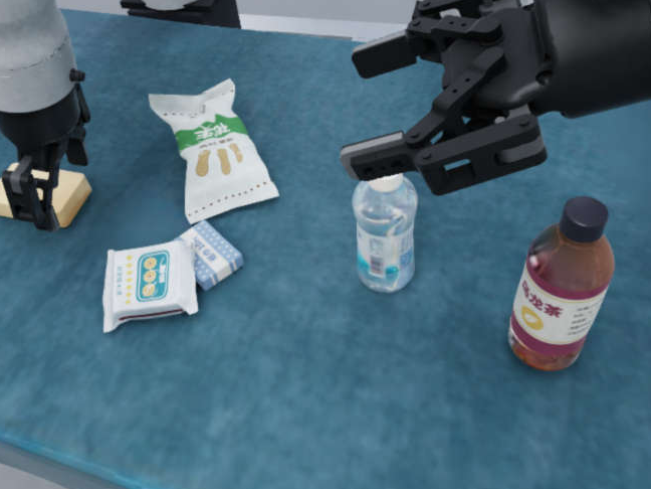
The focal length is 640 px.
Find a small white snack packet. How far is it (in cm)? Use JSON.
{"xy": [153, 290], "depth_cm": 67.0}
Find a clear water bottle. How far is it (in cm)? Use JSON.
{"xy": [377, 217], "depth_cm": 57.2}
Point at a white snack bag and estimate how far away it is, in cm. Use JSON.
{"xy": [220, 146], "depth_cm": 77.5}
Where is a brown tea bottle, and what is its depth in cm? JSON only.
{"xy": [560, 266], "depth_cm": 48.5}
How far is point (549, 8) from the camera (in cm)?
31.1
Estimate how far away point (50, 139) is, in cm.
57.7
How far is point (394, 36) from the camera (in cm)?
40.2
